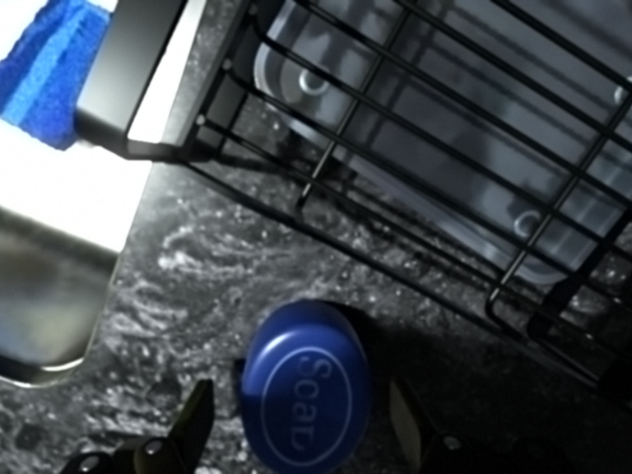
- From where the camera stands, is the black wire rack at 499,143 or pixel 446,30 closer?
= pixel 446,30
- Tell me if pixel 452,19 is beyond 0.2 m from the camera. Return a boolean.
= false
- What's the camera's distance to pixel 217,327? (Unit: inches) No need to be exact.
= 7
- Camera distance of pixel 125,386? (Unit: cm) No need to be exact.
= 17
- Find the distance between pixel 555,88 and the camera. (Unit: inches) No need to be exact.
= 6
